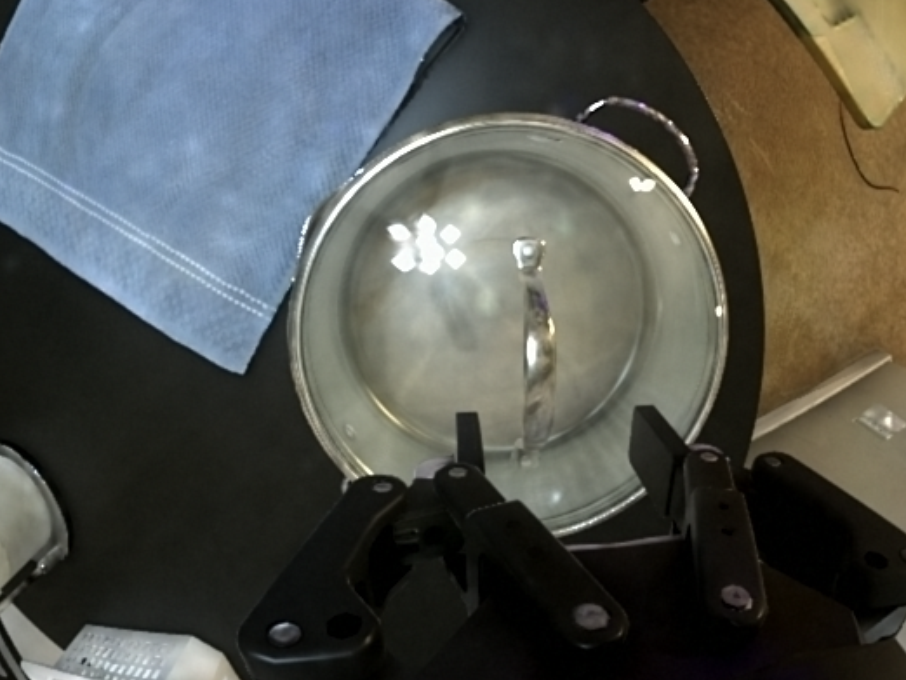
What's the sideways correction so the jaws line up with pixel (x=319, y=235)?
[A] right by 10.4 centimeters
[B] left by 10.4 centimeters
[B]
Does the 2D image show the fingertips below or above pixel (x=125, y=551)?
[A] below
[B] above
[B]
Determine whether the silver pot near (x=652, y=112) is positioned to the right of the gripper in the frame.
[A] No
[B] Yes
[B]
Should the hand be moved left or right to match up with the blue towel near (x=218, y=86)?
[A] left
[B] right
[A]
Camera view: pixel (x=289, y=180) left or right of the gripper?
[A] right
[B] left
[B]
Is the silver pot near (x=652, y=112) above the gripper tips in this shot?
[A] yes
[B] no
[A]
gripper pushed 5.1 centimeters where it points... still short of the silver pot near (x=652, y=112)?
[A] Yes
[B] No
[A]
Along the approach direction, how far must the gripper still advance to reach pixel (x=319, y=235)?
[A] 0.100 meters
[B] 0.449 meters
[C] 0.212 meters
[A]
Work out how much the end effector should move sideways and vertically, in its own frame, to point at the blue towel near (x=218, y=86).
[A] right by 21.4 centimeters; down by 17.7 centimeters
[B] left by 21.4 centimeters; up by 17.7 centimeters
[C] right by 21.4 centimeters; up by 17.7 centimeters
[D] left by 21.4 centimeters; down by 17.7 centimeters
[B]
